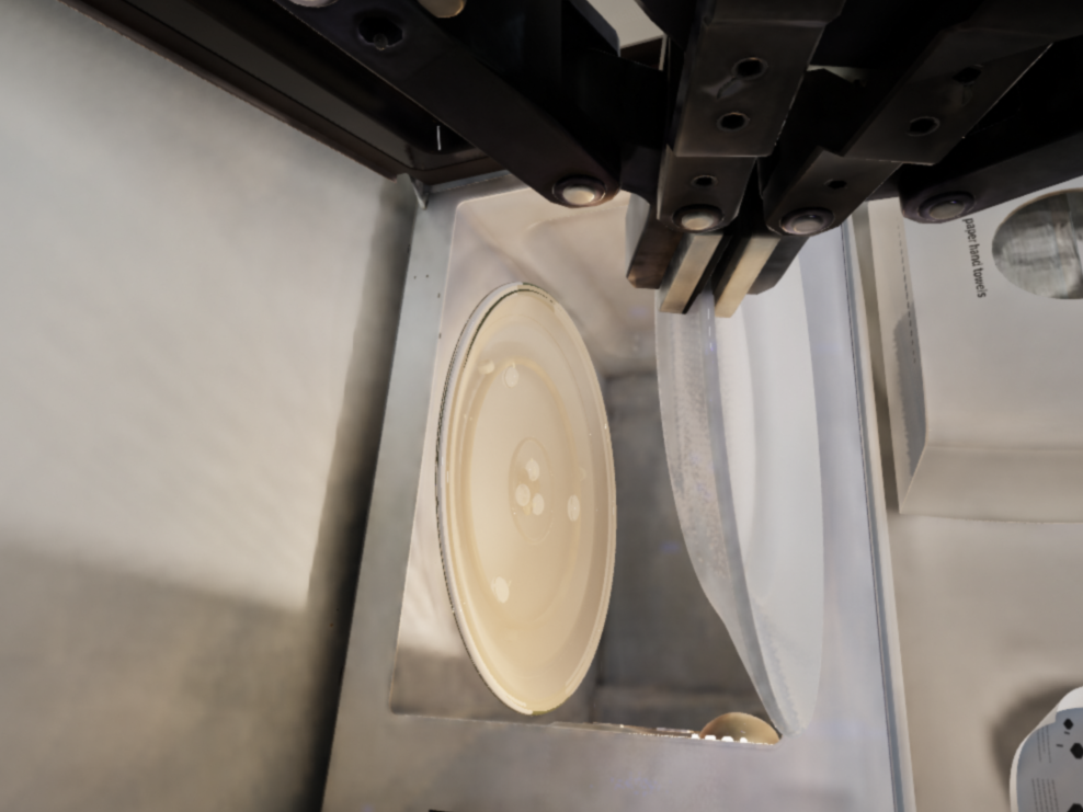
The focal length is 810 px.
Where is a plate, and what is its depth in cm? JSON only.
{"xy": [763, 361], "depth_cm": 29.8}
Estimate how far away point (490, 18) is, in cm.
9.3
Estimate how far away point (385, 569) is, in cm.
39.7
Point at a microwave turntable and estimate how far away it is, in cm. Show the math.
Position in the image: (509, 426)
Opposite edges: (525, 282), (525, 715)
Size in pixels = 715 − 282 = 433 px
Real size ≈ 25.7 cm
Distance from the camera = focal length × real size / size in pixels = 810 × 25.7 / 433 = 48.1 cm
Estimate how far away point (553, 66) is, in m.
0.10
